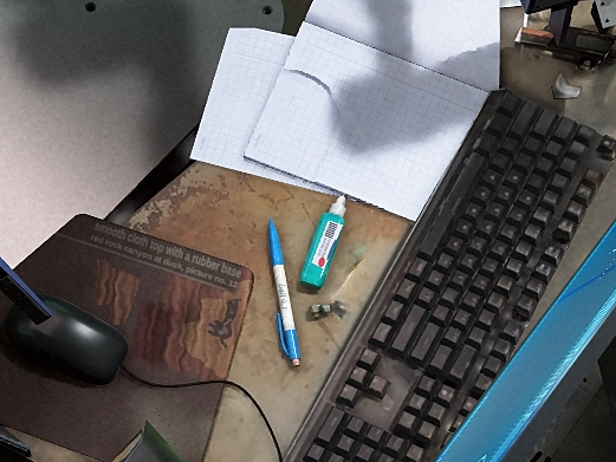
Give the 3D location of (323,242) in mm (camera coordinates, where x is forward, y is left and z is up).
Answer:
(2041, -14, -11)

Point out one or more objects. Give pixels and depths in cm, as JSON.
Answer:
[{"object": "black keyboard", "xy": [529, 208], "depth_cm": 205.1}]

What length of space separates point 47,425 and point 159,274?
17.4cm

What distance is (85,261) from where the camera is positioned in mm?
2034

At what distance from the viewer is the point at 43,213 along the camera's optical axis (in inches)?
97.96

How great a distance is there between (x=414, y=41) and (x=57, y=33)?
23.56 inches

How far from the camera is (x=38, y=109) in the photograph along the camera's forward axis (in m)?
2.54

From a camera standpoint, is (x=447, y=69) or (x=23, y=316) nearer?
(x=23, y=316)

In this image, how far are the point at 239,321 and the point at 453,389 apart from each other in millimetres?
208

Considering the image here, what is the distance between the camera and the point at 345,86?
2110 mm

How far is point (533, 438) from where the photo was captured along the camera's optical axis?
1594 millimetres

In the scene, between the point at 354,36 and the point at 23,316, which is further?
the point at 354,36

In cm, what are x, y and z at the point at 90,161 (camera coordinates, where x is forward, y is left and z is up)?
(251.6, 24.7, 7.9)

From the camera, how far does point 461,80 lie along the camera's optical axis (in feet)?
6.97

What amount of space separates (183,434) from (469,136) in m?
0.40

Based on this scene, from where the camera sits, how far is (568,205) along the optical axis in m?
2.05

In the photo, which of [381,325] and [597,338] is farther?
[381,325]

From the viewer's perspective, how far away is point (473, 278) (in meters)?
2.03
